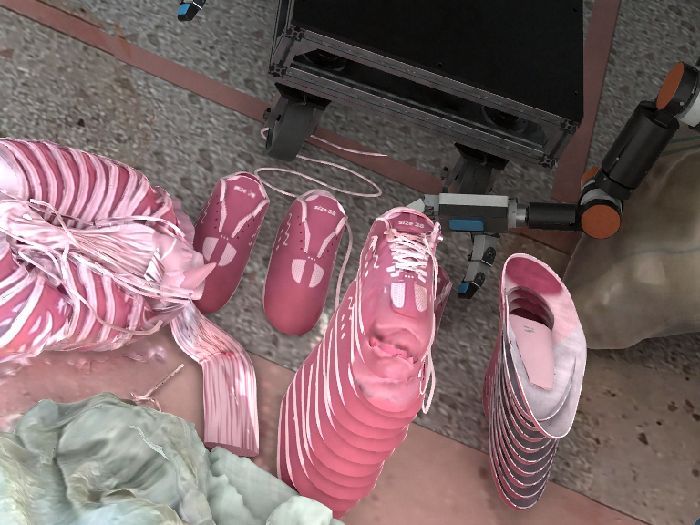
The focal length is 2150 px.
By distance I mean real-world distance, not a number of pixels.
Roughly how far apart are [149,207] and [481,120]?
606 millimetres

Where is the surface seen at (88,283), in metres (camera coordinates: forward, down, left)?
(3.234, 0.032, 0.393)

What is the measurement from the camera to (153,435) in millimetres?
3110

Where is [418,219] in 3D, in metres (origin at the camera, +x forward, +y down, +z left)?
(3.104, -0.063, -0.099)

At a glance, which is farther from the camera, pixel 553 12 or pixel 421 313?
pixel 553 12

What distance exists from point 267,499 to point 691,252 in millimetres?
885

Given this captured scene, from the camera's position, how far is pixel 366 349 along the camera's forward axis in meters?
3.01

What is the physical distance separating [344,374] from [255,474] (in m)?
0.24

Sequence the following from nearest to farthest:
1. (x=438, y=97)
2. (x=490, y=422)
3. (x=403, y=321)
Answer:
(x=403, y=321) < (x=490, y=422) < (x=438, y=97)

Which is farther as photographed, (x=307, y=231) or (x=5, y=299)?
(x=307, y=231)

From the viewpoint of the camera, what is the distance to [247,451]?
3.29m

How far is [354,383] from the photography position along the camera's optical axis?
3047 mm

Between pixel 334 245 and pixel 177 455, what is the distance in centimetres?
60.1

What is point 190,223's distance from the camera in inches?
135.02

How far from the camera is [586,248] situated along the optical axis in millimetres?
3783

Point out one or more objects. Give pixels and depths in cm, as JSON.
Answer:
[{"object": "pink striped band", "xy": [223, 426], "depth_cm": 329.7}]

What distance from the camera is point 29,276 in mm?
3191

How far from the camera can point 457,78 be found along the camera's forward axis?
3.51 metres
